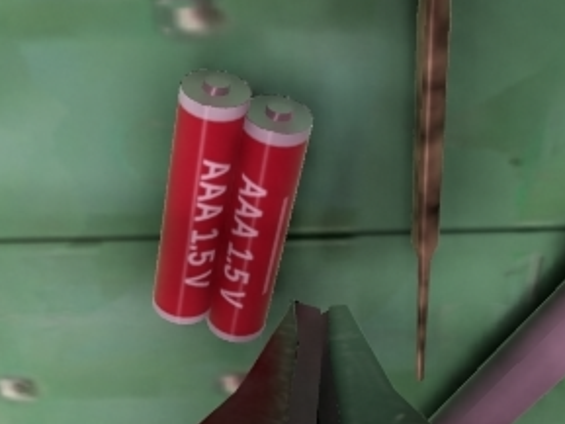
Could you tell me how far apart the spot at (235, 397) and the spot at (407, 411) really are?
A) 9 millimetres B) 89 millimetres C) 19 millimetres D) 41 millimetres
C) 19 millimetres
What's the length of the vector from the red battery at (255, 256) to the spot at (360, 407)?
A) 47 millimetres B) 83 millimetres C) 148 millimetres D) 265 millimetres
A) 47 millimetres
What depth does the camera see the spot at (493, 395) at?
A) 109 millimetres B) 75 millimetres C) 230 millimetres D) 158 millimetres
D) 158 millimetres
